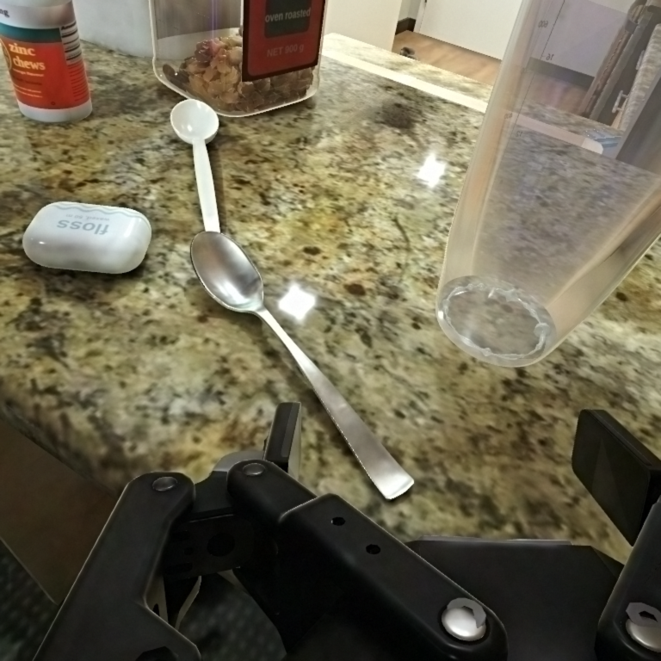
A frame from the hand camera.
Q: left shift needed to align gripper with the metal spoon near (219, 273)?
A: yes
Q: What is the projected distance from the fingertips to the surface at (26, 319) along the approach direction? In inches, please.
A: 2.7in
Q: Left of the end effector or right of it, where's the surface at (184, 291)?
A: left
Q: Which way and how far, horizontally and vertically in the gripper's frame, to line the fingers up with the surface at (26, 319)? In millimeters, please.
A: left by 181mm, up by 15mm
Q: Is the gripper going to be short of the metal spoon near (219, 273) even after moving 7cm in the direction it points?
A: yes
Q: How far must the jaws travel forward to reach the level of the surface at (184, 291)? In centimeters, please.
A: 10.3cm
